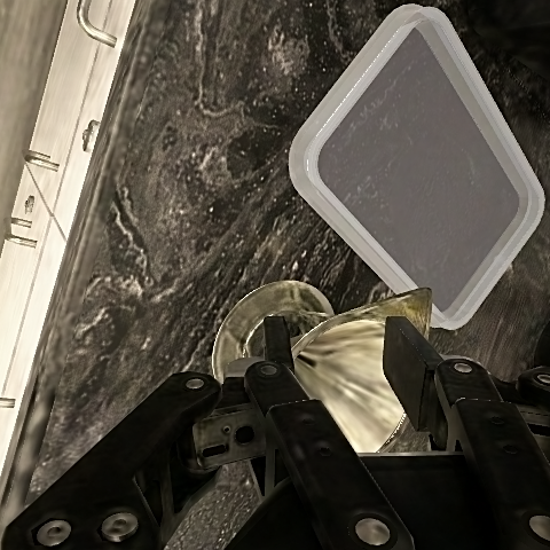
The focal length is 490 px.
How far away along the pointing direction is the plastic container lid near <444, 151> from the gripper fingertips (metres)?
0.214 m.

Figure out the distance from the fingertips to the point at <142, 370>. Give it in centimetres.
17.0 cm.

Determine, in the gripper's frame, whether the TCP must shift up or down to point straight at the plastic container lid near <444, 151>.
Up.

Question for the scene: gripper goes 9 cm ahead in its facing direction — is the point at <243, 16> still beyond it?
Yes.

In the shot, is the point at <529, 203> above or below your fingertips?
Above.

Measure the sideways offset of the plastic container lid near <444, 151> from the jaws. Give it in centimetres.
11.6 cm to the right.

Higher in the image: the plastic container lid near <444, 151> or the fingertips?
The plastic container lid near <444, 151>.

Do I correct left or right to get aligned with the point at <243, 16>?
Left.

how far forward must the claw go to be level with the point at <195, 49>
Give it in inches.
5.3 in.

